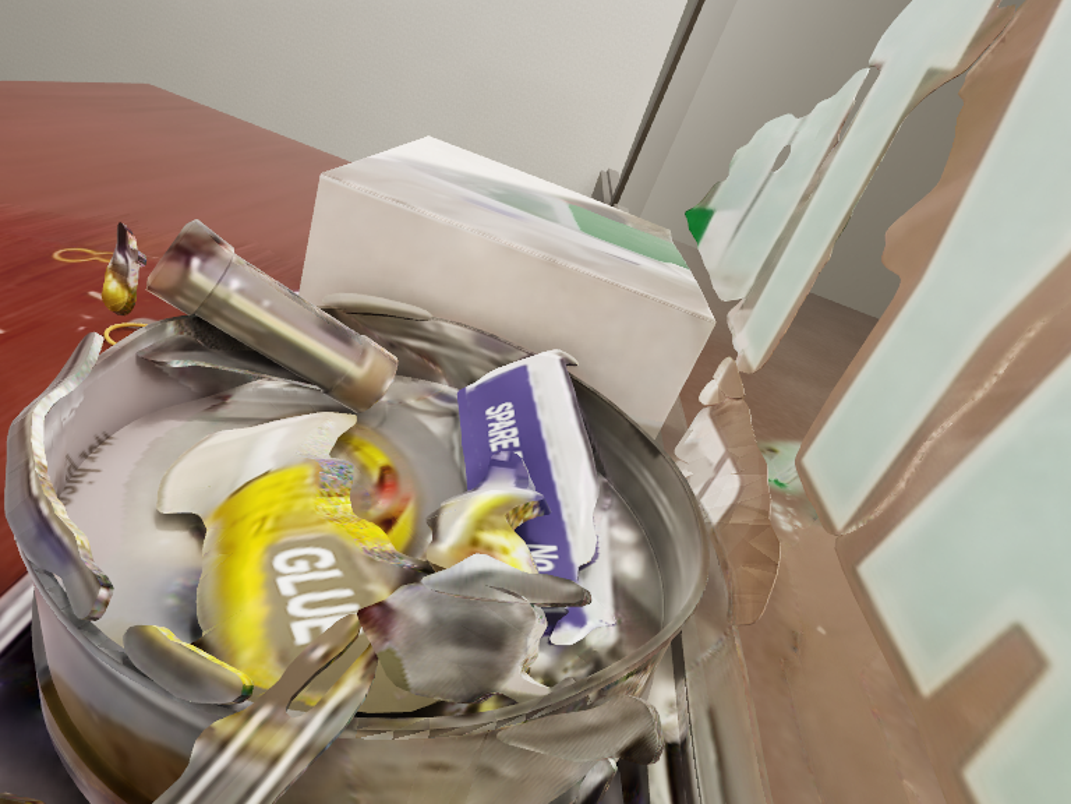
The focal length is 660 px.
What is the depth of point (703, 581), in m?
0.186
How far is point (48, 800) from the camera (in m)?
0.160
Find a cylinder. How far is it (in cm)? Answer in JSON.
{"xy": [325, 356], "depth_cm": 24.7}
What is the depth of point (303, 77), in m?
1.452
